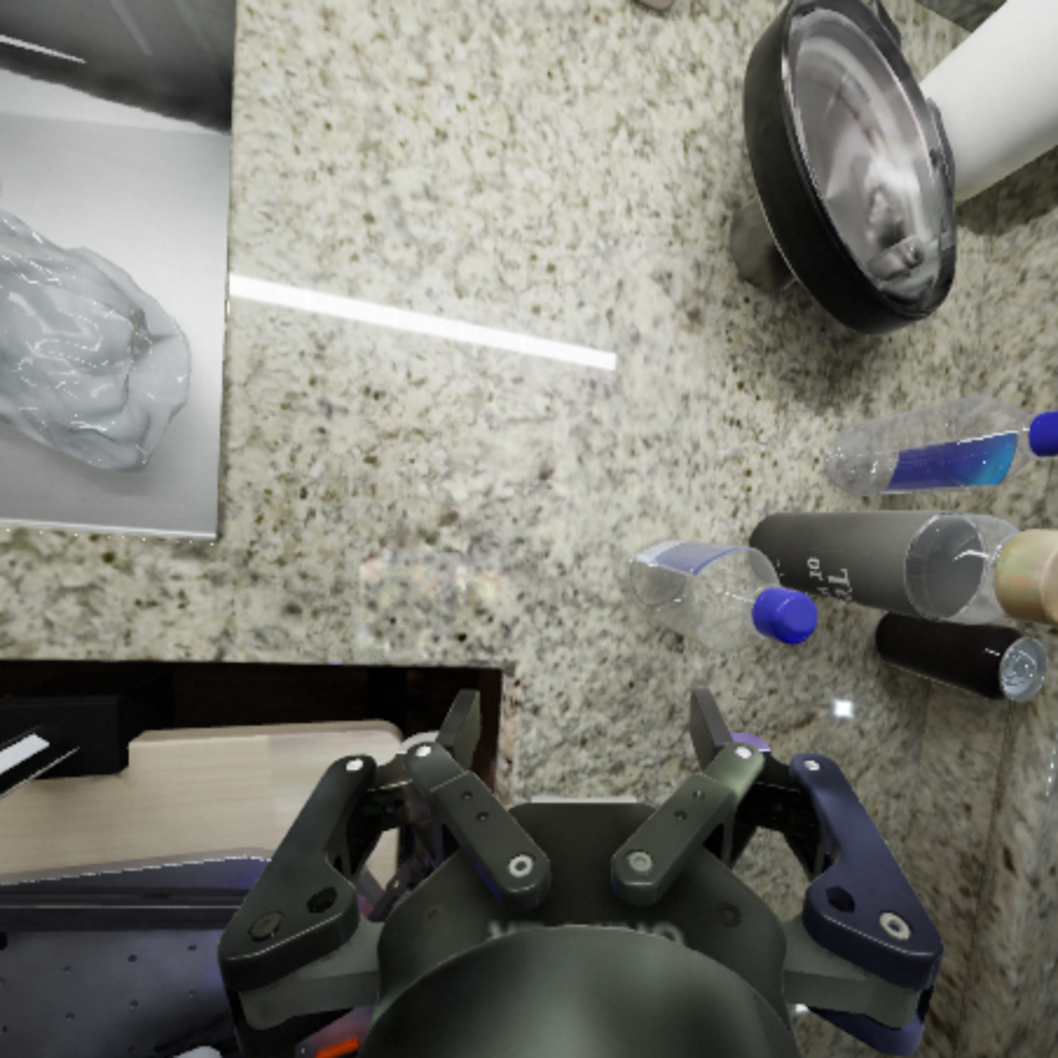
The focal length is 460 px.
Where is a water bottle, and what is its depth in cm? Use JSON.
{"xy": [661, 591], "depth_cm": 33.0}
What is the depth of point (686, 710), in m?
0.441
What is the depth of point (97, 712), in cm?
35.2
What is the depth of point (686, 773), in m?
0.447
